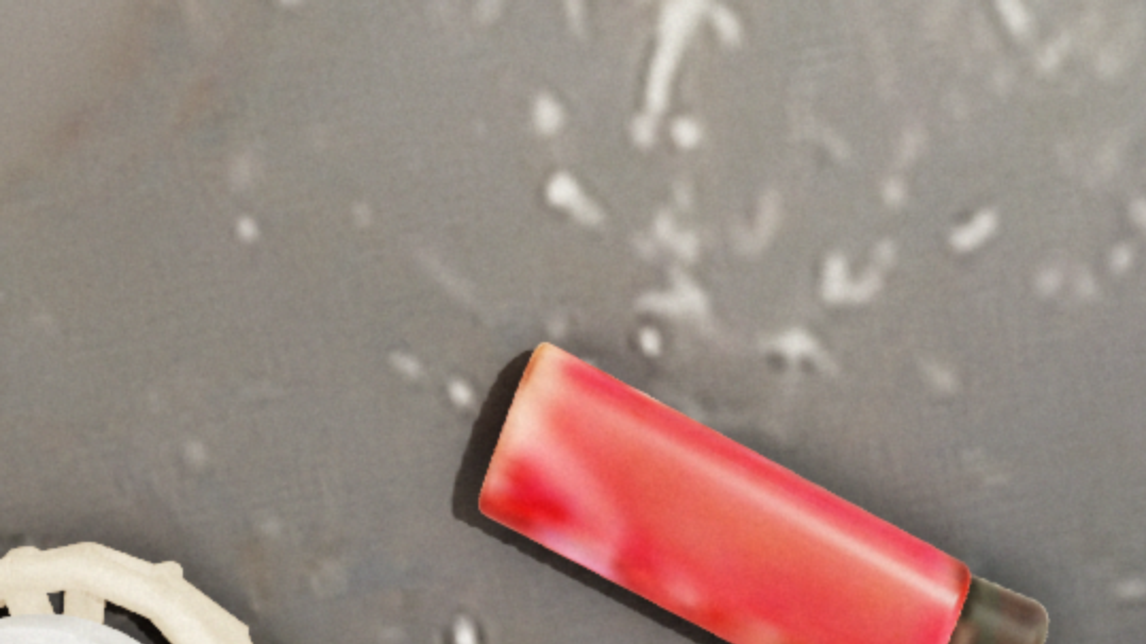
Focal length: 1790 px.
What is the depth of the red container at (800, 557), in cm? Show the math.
Physical span ≈ 2.4 cm
Edge pixels: (723, 639), (806, 480)
Span in pixels = √((806 − 723)² + (639 − 480)²) = 179 px
Distance from the camera = focal length × physical span ÷ span in pixels = 1790 × 2.4 ÷ 179 = 24.0 cm
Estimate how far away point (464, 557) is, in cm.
24.8
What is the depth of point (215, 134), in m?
0.234
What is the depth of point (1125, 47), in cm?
22.7
